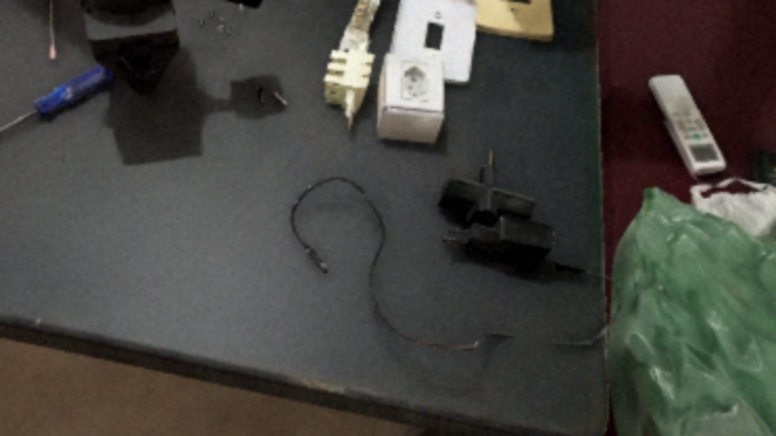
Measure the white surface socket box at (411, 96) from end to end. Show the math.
Real size: about 7.5 cm
Edge pixels: (407, 139), (415, 56)
Apparent size = sqrt((415 - 407)^2 + (139 - 56)^2) = 83 px
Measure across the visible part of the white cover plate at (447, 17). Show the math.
Real size: about 8.1 cm
Edge pixels: (394, 27), (473, 43)
Apparent size = sqrt((473 - 394)^2 + (43 - 27)^2) = 81 px
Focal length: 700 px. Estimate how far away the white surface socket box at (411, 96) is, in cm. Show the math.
Depth = focal length * real size / apparent size = 700 * 7.5 / 83 = 63.3 cm
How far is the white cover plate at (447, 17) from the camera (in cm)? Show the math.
Depth = focal length * real size / apparent size = 700 * 8.1 / 81 = 70.0 cm
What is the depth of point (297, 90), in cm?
65.0
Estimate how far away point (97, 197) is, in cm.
56.9
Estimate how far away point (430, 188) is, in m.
0.609
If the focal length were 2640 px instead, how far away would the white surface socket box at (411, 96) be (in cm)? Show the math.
Depth = focal length * real size / apparent size = 2640 * 7.5 / 83 = 238.6 cm
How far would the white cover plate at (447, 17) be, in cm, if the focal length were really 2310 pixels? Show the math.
Depth = focal length * real size / apparent size = 2310 * 8.1 / 81 = 231.0 cm
